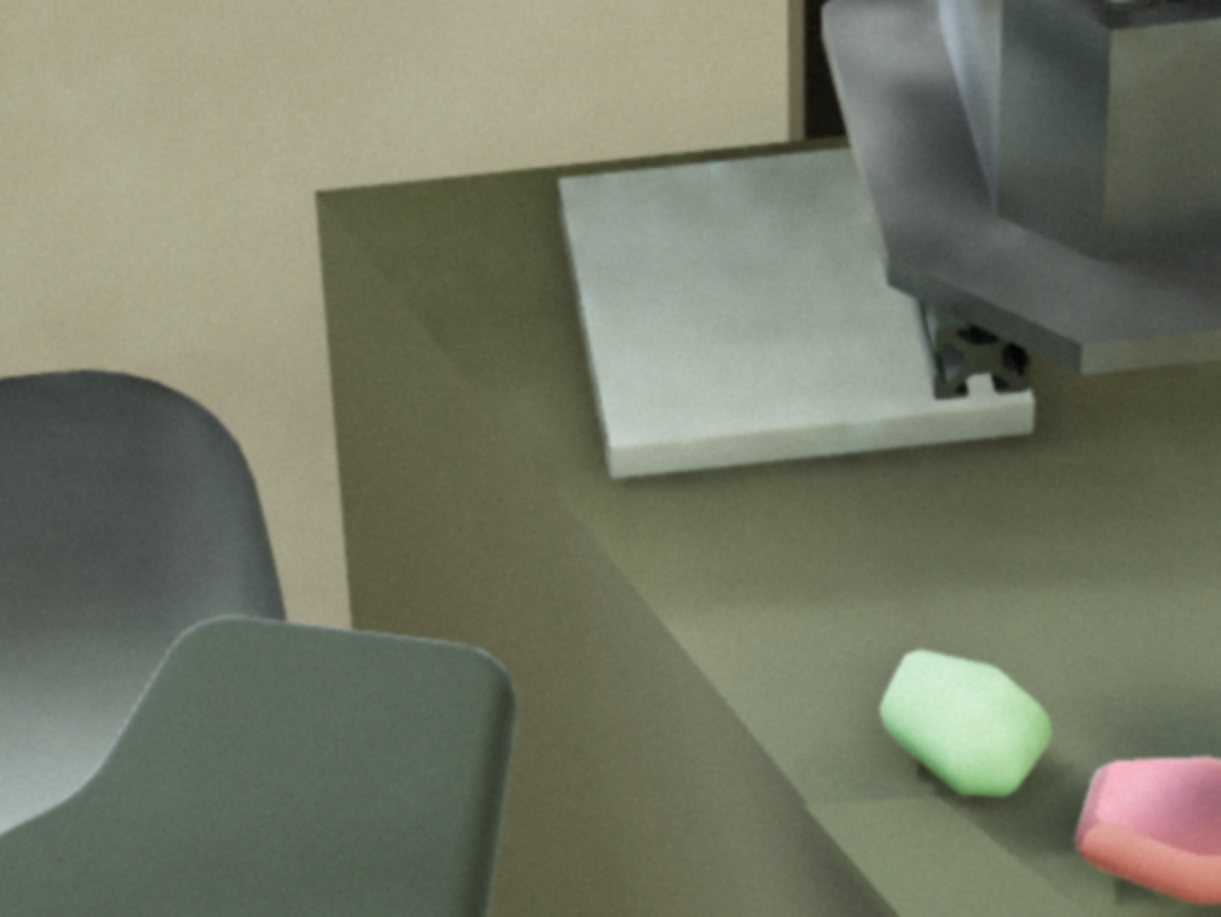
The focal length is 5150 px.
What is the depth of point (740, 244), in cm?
137.0
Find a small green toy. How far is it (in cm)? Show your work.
Location: (983, 736)
Edge pixels: (899, 665), (1028, 772)
Apparent span = √((1028 - 899)² + (772 - 665)²) = 168 px
Physical span ≈ 4.2 cm
Distance from the camera = focal length × physical span / apparent span = 5150 × 4.2 / 168 = 128.8 cm
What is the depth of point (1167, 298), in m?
1.030
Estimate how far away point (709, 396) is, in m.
1.325
